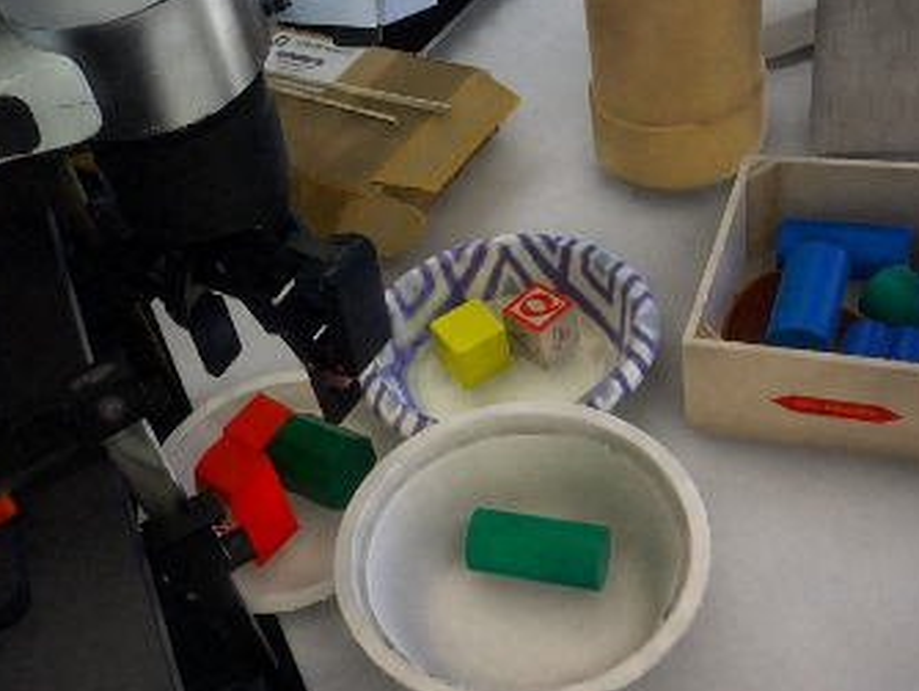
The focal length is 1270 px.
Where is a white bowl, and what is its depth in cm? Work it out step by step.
Pixel: (546, 670)
Edges: (333, 558), (712, 558)
Span in the image = 712 − 333 = 379 px
Real span ≈ 15.4 cm
Distance from the camera = focal length × real span / span in the image = 1270 × 15.4 / 379 = 51.6 cm
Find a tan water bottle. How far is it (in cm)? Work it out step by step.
Pixel: (647, 108)
Edges: (586, 24), (761, 19)
Span in the image = √((761 − 586)² + (24 − 19)²) = 175 px
Real span ≈ 8.8 cm
Distance from the camera = focal length × real span / span in the image = 1270 × 8.8 / 175 = 63.9 cm
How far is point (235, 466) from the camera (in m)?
0.595
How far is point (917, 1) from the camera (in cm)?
62.4
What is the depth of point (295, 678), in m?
1.456
